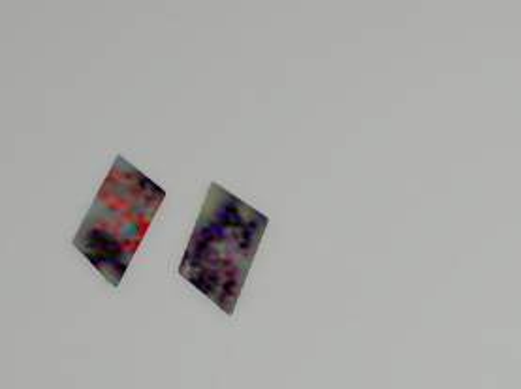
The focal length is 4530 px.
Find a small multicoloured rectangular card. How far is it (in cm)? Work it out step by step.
Position in the image: (102, 228)
Endpoints: (90, 206), (144, 235)
Size in the image = √((144 − 90)² + (235 − 206)²) = 61 px
Physical size ≈ 3.2 cm
Depth = focal length × physical size / size in the image = 4530 × 3.2 / 61 = 237.6 cm
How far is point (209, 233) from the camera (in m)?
2.378
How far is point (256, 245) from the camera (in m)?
2.380
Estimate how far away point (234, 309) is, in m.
2.350
